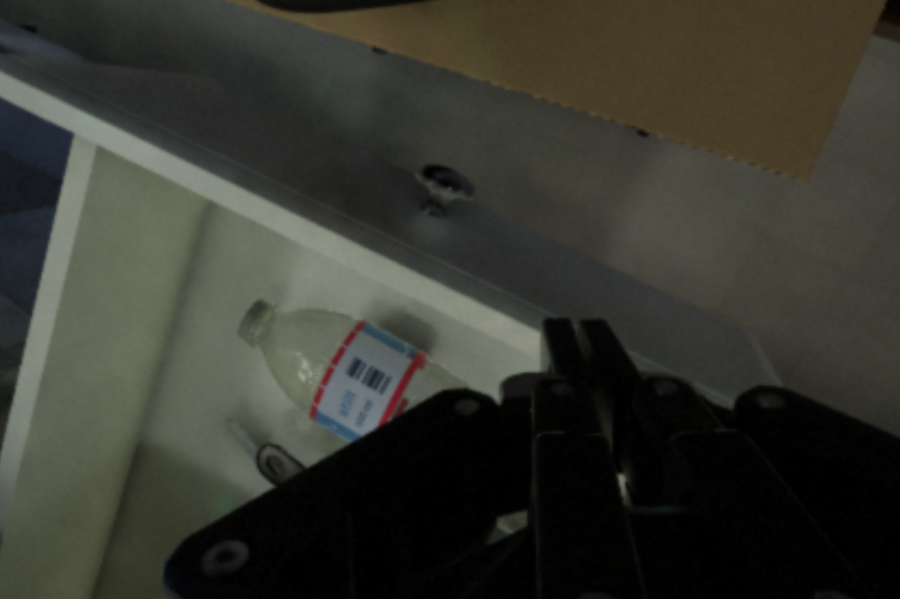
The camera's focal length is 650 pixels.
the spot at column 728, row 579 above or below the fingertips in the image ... below
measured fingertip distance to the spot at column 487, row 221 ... 18.7 centimetres
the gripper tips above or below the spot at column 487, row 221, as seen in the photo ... below
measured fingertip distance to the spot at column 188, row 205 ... 28.9 centimetres
